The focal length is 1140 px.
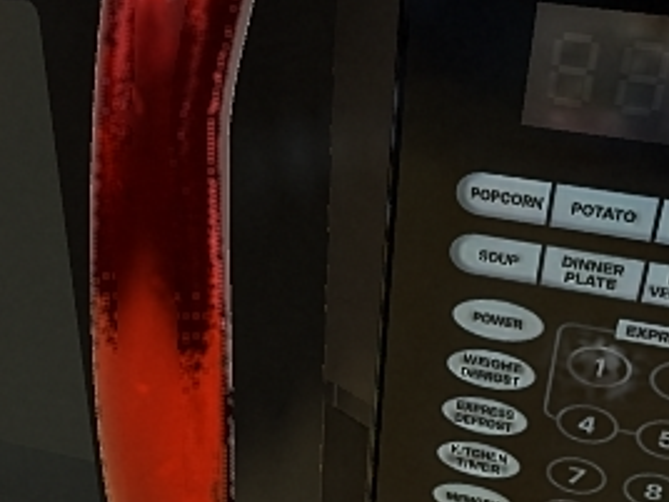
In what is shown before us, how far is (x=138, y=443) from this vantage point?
0.21m

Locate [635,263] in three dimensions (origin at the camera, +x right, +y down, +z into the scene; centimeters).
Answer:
(5.5, 0.2, 21.6)

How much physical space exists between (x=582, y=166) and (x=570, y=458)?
0.238 feet

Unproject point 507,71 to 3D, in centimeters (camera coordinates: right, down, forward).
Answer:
(3.0, -3.1, 19.9)

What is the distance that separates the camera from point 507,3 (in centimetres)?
19.1

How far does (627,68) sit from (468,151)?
3.2 centimetres

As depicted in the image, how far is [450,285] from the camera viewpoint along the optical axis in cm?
22.9

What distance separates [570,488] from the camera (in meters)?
0.25

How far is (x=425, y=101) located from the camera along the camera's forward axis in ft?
0.68

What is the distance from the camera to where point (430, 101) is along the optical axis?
0.21 meters

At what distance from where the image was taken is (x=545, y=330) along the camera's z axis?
23.0 centimetres

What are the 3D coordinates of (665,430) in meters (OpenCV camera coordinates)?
(0.066, 0.036, 0.238)

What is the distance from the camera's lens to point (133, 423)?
206 millimetres

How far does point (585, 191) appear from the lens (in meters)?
0.21
